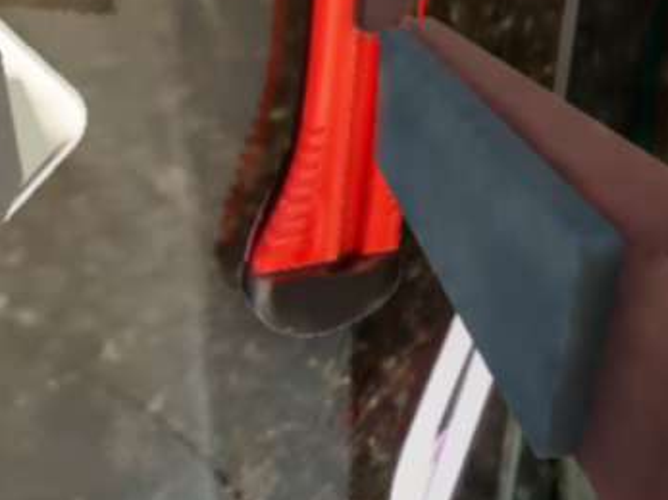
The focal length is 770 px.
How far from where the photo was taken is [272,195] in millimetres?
182

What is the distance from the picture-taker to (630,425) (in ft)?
0.181

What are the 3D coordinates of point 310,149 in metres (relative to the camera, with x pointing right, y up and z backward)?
(-0.006, 0.023, -0.172)

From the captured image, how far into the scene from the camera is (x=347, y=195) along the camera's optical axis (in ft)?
0.622

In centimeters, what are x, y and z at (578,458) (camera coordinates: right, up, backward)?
(1.8, -1.6, -6.3)

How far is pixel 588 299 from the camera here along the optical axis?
56 mm

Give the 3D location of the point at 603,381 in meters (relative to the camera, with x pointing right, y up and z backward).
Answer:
(0.018, -0.009, -0.058)

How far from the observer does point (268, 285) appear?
0.181 meters

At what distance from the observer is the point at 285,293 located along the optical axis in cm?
18.6

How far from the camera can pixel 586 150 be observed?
0.212ft

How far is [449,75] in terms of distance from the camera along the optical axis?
8.4 cm

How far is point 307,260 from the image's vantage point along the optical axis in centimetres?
18.6
